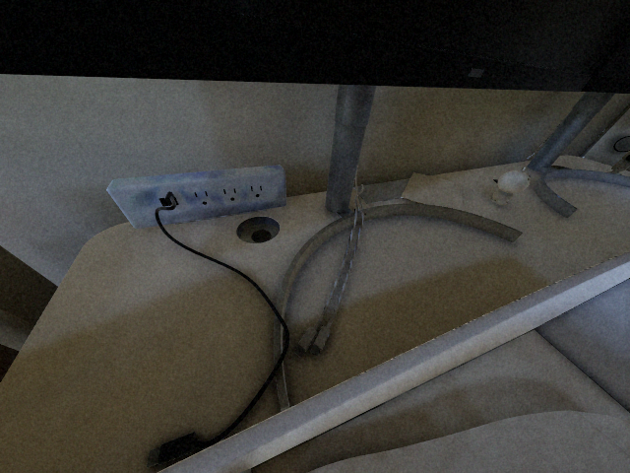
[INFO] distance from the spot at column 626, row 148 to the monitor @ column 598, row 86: 0.848 m
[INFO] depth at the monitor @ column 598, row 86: 0.281 m
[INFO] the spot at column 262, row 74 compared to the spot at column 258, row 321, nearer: the spot at column 262, row 74
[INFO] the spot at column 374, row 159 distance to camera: 0.426 m
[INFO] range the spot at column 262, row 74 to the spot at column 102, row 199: 0.356 m
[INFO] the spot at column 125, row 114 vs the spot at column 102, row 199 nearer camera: the spot at column 125, row 114
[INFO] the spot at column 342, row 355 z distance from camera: 0.184 m
